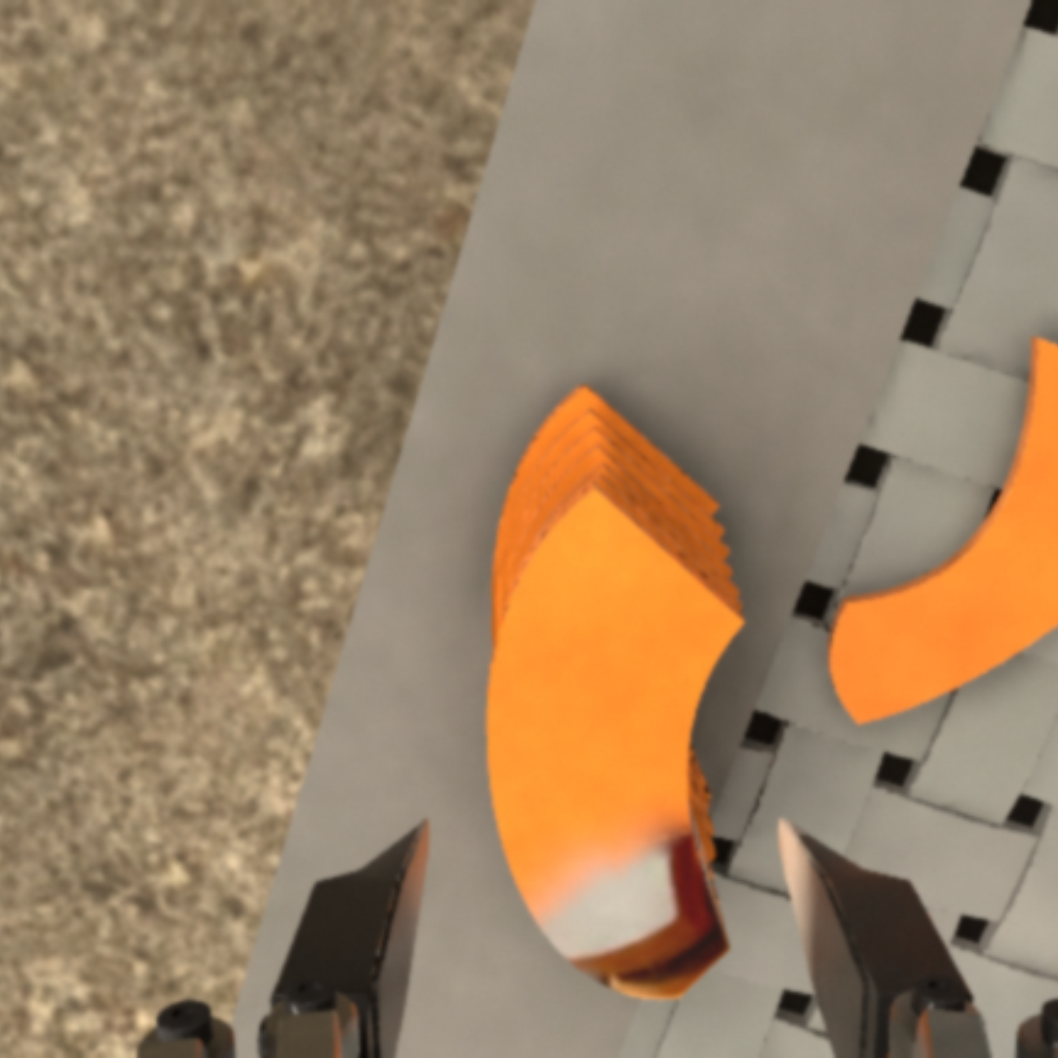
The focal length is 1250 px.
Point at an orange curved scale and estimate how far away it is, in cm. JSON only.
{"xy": [613, 633], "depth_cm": 24.3}
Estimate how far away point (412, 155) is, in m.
0.627
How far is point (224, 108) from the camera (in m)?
0.626
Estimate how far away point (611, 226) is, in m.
0.267
